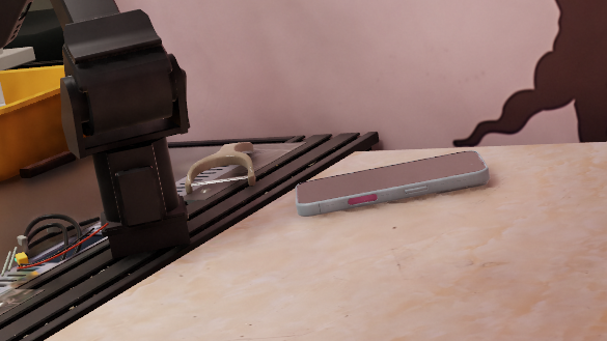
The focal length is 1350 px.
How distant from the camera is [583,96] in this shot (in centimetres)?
116.5

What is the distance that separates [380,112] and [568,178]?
29.6 cm

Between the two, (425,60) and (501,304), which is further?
(425,60)

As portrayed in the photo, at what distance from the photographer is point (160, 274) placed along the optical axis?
94.4cm

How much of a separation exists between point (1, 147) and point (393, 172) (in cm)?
44.9

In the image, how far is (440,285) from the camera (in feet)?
2.692

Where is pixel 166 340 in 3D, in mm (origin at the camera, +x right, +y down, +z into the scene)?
(-82, 102, 809)

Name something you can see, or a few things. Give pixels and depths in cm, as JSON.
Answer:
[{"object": "cream handled peeler", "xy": [228, 158], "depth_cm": 117.3}, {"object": "light grey phone case", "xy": [384, 196], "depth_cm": 101.8}, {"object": "dark reddish-brown bar", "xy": [45, 164], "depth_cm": 134.7}]

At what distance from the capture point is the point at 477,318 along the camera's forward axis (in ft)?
2.480

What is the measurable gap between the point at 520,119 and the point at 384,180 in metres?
0.209

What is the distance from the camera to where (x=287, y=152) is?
49.00 inches

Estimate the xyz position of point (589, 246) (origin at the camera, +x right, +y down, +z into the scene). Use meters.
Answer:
(0.179, 0.047, 0.844)

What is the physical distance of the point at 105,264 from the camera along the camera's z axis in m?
0.992

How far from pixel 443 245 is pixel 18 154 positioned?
586 mm

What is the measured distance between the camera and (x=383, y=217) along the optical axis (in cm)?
98.7

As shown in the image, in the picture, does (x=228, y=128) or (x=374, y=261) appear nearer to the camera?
(x=374, y=261)

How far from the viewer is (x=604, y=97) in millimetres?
1157

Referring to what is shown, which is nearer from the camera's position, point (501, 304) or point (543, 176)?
point (501, 304)
